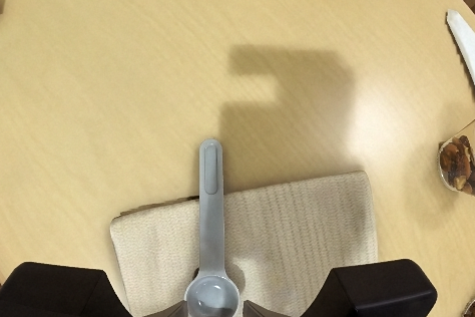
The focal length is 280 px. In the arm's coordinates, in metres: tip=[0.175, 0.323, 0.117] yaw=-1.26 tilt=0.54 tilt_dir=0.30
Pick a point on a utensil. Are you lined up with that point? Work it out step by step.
Utensil: pixel (211, 284)
Spot straight below the gripper: (214, 278)
Error right in the picture ≈ -0.003 m
Error up in the picture ≈ -0.005 m
Picture right, in the arm's axes = (cos(yaw), sin(yaw)) = (cos(-1.26), sin(-1.26)) = (0.306, -0.952)
Picture up, in the arm's axes = (-sin(yaw), cos(yaw)) = (0.952, 0.306)
Move = error right × picture right + error up × picture up = -0.003 × (0.306, -0.952) + (-0.005) × (0.952, 0.306) = (-0.006, 0.001) m
Goal = tip + move = (0.175, 0.323) + (-0.006, 0.001) = (0.169, 0.324) m
Distance to move = √((-0.006)² + 0.001²) = 0.006 m
Lined up (within 0.02 m)? 0.006 < 0.02, so yes
